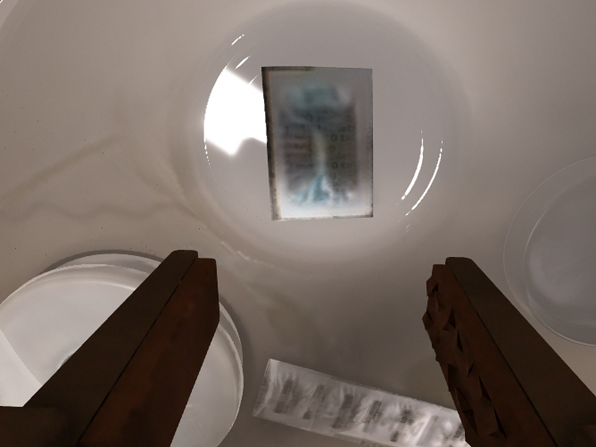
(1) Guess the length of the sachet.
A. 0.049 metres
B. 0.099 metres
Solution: A
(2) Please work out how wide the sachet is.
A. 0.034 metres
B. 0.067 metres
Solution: A
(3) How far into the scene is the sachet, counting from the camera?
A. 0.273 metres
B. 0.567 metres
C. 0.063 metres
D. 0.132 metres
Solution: D
